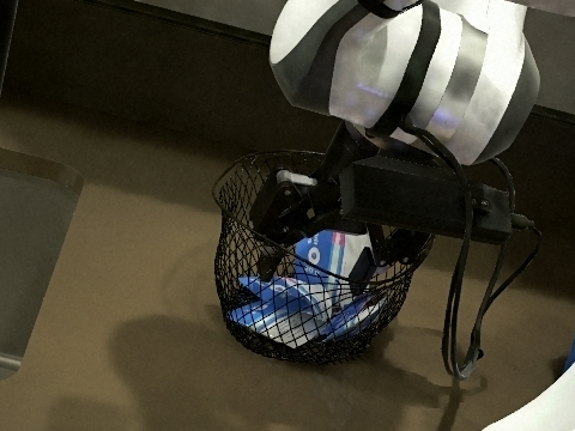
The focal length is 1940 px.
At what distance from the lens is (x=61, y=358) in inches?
57.63

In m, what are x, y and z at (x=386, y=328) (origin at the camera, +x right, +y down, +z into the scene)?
(0.083, 0.095, 1.631)

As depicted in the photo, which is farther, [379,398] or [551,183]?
[551,183]

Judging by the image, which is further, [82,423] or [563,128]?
[563,128]

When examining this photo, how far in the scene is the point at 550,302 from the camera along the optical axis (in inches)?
68.90

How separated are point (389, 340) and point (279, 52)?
15.12 inches

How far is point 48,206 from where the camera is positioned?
1.777 m

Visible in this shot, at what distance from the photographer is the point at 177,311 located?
156.9 centimetres

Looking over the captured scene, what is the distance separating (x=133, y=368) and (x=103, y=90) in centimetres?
45.5

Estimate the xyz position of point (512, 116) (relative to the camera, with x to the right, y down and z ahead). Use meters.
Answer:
(0.152, -0.067, 1.315)

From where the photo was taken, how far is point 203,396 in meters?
1.466

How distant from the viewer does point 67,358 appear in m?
1.466

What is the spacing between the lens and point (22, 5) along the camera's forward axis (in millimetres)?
1836

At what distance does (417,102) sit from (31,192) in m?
0.572

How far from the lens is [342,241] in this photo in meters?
1.633

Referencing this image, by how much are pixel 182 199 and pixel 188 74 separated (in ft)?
0.527

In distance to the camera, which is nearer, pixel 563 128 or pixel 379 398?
pixel 379 398

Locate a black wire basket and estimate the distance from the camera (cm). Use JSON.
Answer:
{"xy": [358, 345], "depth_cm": 155.9}
